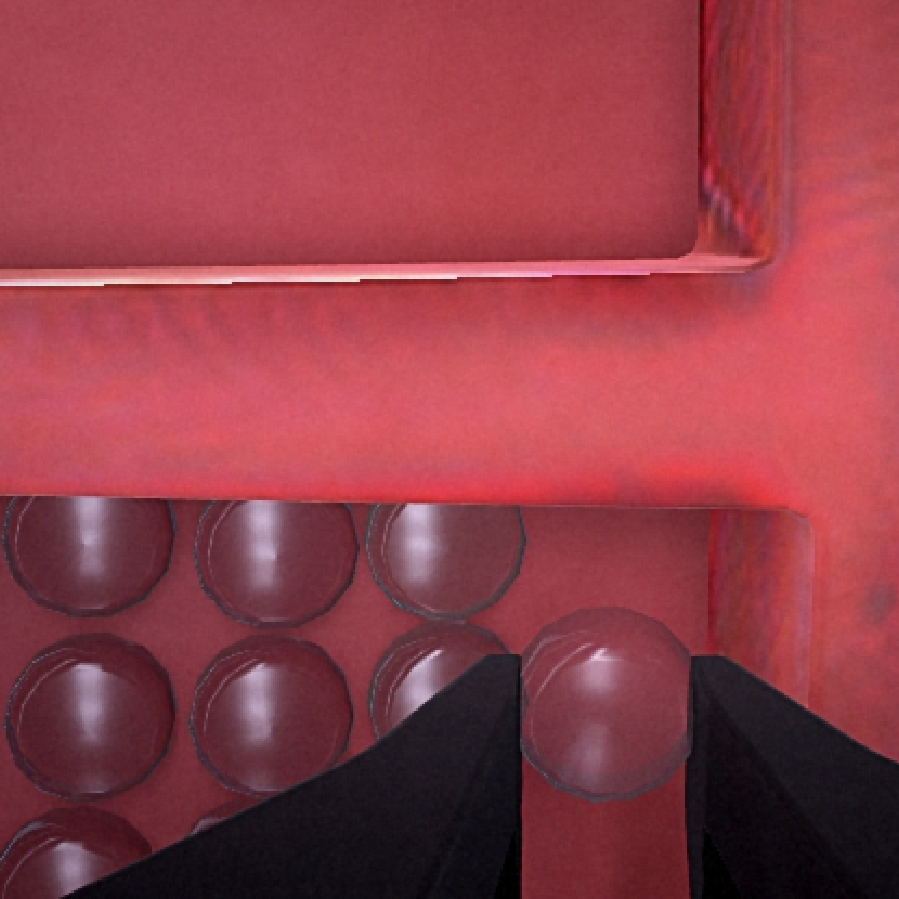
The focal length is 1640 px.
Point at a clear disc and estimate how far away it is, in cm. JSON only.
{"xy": [620, 702], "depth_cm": 11.9}
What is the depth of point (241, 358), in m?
0.120
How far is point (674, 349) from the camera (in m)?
0.127
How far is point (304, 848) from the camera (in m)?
0.072
